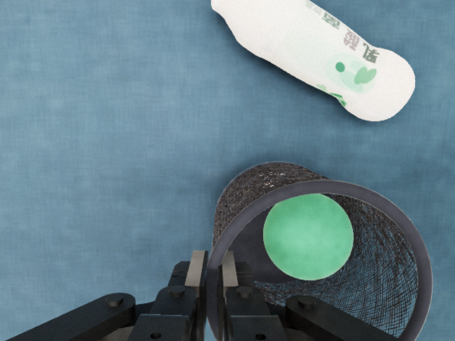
**Question:** How much reach is still needed along the approach axis to get level with the white bottle at (331, 47), in inches? Digits only.
**Answer:** 2.0

**Question:** Verify: TCP axis passes within 2 in of the white bottle at (331, 47). (yes/no)
**Answer:** no

